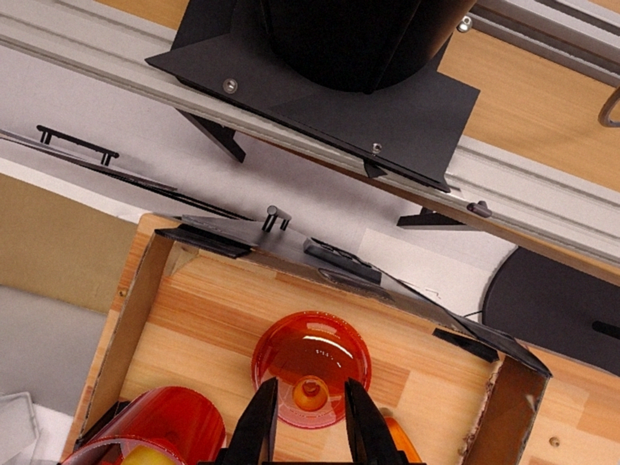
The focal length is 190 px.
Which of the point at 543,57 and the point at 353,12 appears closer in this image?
the point at 353,12

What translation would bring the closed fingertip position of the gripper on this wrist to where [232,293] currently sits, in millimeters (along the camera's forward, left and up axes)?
(21, 57, 57)

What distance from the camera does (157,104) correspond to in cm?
65.5

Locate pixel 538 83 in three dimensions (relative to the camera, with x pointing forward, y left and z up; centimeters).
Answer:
(14.6, -17.1, 11.1)

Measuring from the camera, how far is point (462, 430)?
0.14 m

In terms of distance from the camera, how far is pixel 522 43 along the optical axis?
0.14 meters

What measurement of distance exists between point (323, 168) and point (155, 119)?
589mm

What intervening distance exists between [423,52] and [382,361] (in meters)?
0.19

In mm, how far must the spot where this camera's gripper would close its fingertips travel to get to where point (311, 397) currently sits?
5

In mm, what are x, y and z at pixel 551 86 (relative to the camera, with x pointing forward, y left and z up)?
(146, -181, 109)

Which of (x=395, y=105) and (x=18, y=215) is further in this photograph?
(x=18, y=215)

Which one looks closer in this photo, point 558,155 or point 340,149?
point 340,149

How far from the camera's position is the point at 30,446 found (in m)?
0.14

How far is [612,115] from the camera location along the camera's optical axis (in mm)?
146

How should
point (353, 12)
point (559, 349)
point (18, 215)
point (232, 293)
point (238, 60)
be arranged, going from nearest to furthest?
point (353, 12), point (238, 60), point (232, 293), point (18, 215), point (559, 349)

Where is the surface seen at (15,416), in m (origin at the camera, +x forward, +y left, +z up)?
(0.134, 0.202, -0.127)

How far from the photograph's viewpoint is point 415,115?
0.11 m

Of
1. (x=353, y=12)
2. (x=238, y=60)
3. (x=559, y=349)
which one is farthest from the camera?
(x=559, y=349)

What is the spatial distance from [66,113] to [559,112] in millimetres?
1170

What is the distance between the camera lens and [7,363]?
16.0cm

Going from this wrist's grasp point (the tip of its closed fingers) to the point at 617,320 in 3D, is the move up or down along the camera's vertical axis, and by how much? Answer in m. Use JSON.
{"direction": "down", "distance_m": 0.188}

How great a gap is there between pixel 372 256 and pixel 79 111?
110.6 cm

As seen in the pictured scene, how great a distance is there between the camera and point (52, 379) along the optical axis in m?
0.16

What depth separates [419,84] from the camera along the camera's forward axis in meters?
0.11

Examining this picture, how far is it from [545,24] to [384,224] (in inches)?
22.11

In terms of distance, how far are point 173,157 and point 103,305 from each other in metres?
0.58

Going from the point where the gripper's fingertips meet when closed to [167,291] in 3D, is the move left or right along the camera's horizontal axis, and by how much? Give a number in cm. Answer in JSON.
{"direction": "left", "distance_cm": 10.4}
